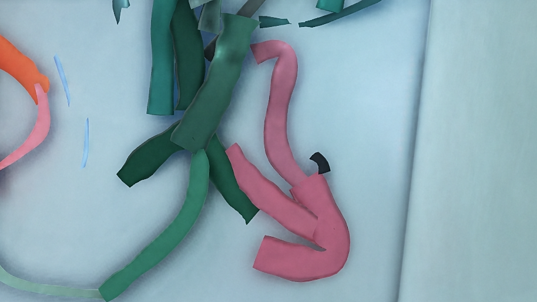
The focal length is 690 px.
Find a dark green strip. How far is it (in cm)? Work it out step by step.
Pixel: (183, 41)
Opposite edges: (175, 55), (204, 54)
Size in pixels = √((204 − 175)² + (55 − 54)²) = 29 px
Real size ≈ 1.1 cm
Depth = focal length × real size / size in pixels = 690 × 1.1 / 29 = 26.2 cm
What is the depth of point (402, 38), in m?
0.28
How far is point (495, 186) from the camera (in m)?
0.17
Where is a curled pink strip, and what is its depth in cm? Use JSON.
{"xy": [325, 231], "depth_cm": 25.5}
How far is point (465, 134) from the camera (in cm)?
20.0
